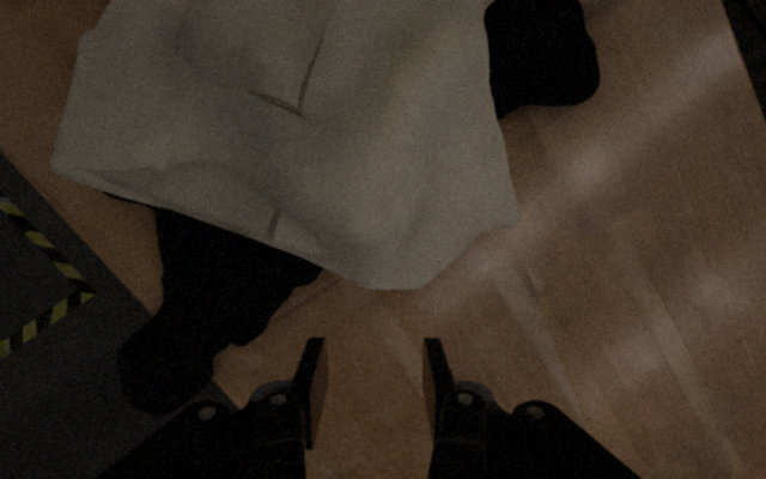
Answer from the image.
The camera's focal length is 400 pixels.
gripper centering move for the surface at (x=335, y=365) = 0.047m left, 0.151m down
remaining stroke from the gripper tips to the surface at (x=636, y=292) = 0.247m
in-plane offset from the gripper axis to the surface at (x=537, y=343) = 0.170m right, 0.127m down
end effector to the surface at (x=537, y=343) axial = 0.246m
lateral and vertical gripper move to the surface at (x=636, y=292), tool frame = 0.267m right, 0.069m down
